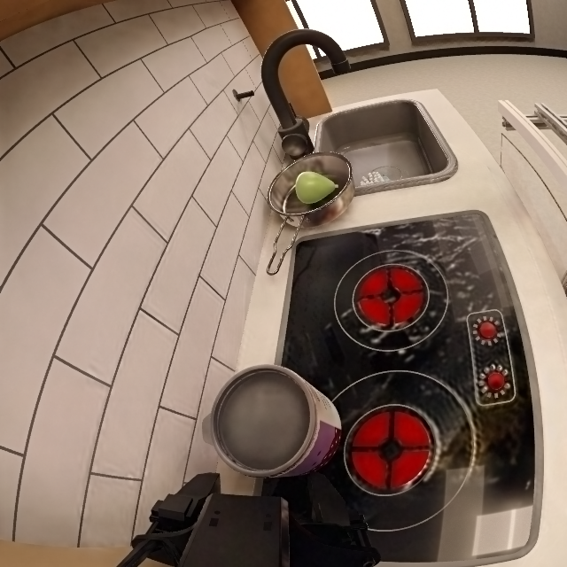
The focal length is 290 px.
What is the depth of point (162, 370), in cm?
16.3
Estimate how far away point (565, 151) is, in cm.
90.6
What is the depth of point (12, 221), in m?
0.085
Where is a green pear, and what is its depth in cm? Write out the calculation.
Pixel: (314, 185)
Edges: (297, 196), (324, 177)
Size in the image = sqrt((324 - 297)**2 + (196 - 177)**2) = 33 px
Physical size ~ 3.4 cm
Distance = focal length * physical size / size in the image = 290 * 3.4 / 33 = 29.9 cm
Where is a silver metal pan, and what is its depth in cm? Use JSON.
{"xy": [337, 171], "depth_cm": 31.6}
